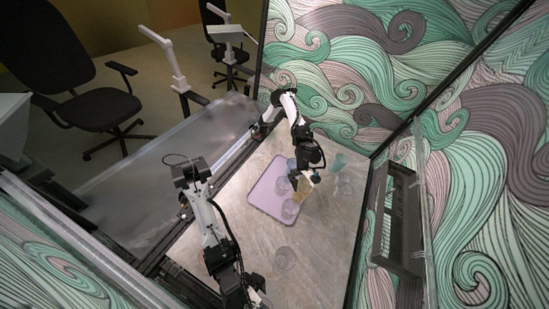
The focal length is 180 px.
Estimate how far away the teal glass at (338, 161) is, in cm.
109.7
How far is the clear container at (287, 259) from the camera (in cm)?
73.6
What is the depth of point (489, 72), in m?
0.67
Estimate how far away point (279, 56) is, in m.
1.18
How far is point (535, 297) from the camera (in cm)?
30.0
